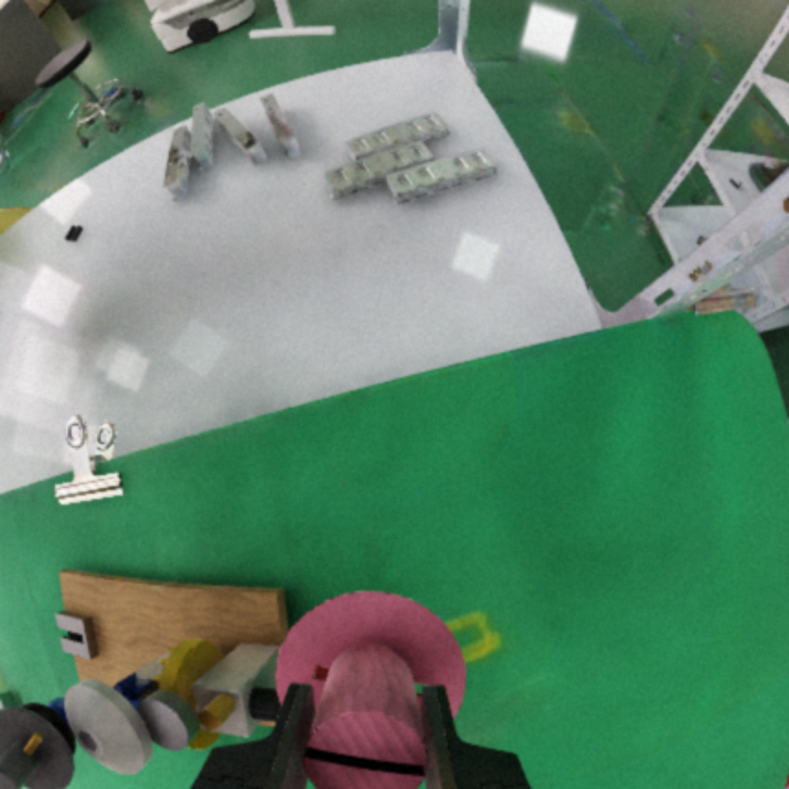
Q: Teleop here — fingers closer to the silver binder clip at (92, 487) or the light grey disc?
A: The light grey disc
